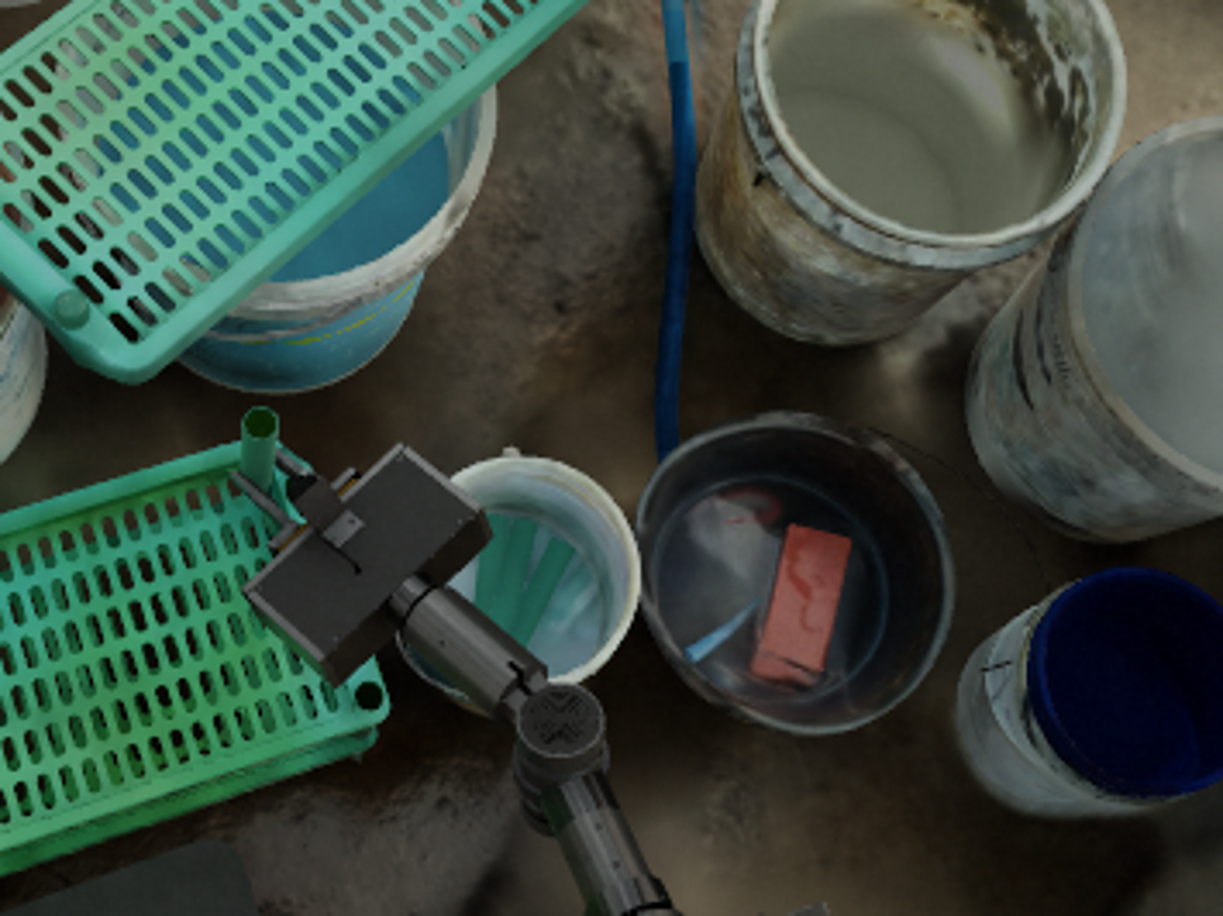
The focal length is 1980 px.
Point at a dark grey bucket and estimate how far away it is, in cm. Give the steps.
Pixel: (752, 470)
Edges: (794, 413), (794, 736)
Apparent span = 736 - 413 = 323 px
Physical span ≈ 26.4 cm
Distance = focal length * physical span / apparent span = 1980 * 26.4 / 323 = 161.8 cm
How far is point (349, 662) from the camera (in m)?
1.309
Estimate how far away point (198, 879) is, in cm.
158.9
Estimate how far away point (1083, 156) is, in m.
1.571
